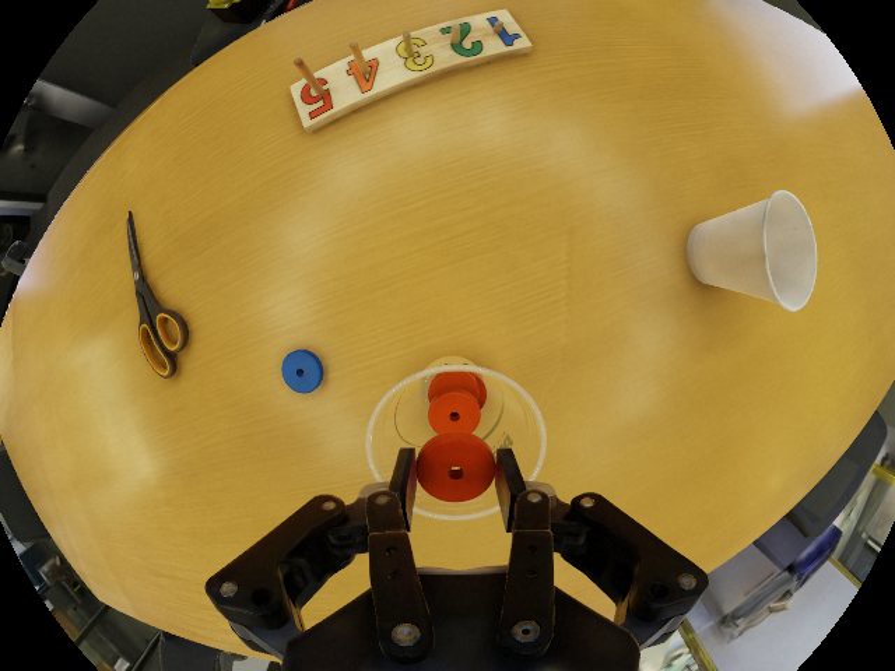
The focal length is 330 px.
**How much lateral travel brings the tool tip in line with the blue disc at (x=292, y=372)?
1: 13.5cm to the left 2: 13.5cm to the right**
1

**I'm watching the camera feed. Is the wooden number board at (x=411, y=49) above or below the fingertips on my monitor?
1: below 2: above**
2

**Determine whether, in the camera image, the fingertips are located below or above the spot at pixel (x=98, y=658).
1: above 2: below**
1

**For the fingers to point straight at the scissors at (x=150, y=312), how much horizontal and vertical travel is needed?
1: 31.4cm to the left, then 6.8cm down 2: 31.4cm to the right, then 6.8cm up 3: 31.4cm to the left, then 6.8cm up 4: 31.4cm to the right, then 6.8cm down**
3

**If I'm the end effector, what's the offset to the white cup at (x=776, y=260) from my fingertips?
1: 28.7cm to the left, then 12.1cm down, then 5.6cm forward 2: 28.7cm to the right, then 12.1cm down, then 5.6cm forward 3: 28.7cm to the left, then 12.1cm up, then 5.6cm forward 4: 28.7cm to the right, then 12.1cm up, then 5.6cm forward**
4

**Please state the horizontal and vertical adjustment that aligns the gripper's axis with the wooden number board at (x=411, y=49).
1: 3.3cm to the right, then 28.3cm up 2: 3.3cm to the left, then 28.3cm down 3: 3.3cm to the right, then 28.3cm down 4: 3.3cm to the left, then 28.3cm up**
4

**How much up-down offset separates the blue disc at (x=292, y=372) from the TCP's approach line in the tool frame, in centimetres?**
1.2cm up

